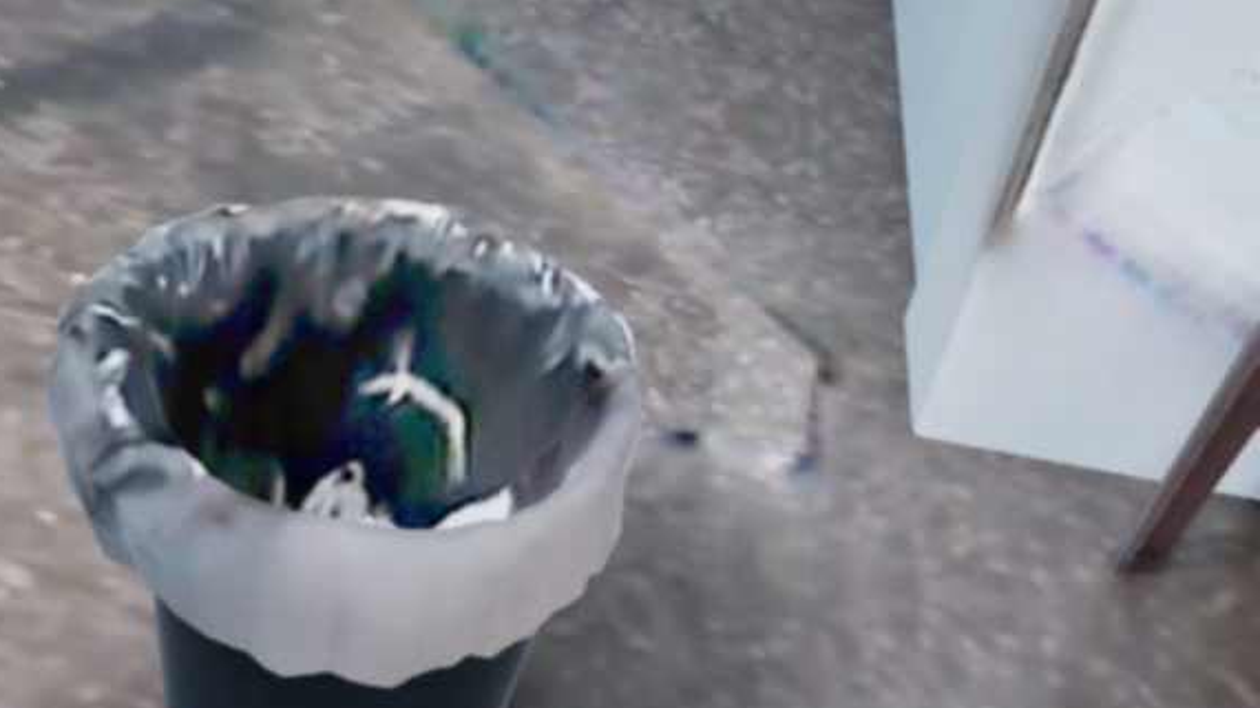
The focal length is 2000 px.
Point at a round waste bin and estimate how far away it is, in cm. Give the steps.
Pixel: (268, 602)
Opposite edges: (141, 578), (636, 376)
Size in the image = sqrt((636 - 141)^2 + (578 - 376)^2) = 535 px
Actual size: about 24.3 cm
Depth = focal length * actual size / size in the image = 2000 * 24.3 / 535 = 90.8 cm
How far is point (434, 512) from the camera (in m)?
1.093
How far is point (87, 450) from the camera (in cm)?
87.0
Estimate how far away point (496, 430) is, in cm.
103.9
